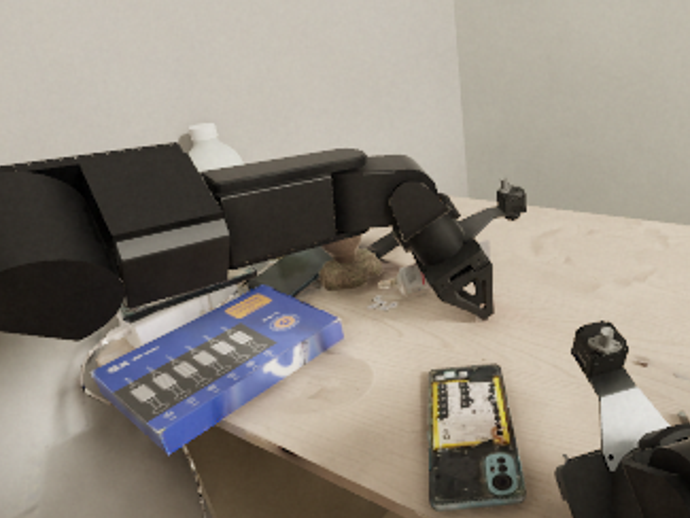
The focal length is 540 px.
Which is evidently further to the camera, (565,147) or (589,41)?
(565,147)

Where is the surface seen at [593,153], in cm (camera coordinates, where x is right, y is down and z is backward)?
(54.3, -23.2, -111.6)

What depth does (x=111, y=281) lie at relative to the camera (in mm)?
422

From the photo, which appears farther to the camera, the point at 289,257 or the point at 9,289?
the point at 289,257

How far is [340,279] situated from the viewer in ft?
2.420

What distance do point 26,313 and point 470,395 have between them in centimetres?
34.9

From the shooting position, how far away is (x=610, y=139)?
107.8 cm

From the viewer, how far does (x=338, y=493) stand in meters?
1.113

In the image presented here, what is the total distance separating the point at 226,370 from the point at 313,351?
9.0 centimetres

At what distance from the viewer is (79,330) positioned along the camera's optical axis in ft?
1.460

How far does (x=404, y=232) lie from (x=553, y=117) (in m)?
0.789

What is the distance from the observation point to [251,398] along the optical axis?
0.571m

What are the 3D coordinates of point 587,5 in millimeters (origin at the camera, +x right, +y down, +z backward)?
(474, -499, -1005)

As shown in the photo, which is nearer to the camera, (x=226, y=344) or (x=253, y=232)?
(x=253, y=232)

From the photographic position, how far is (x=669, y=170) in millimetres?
1022

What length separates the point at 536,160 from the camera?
121.4 centimetres

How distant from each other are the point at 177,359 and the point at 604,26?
96.2 cm
